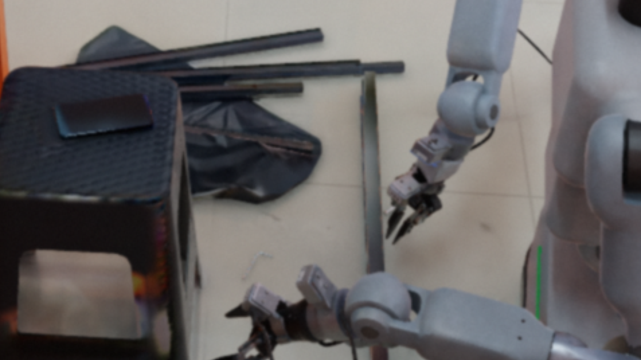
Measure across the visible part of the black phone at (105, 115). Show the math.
Real size ≈ 14.5 cm
Edges: (56, 122), (150, 110)
Apparent size = √((150 − 56)² + (122 − 110)²) = 95 px
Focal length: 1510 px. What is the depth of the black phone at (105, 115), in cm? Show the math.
Depth = focal length × real size / apparent size = 1510 × 14.5 / 95 = 230.5 cm
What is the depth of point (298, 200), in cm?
287.6
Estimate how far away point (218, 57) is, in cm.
317.1
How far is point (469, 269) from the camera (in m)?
2.76
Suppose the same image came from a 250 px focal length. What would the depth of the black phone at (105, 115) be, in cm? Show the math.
Depth = focal length × real size / apparent size = 250 × 14.5 / 95 = 38.2 cm
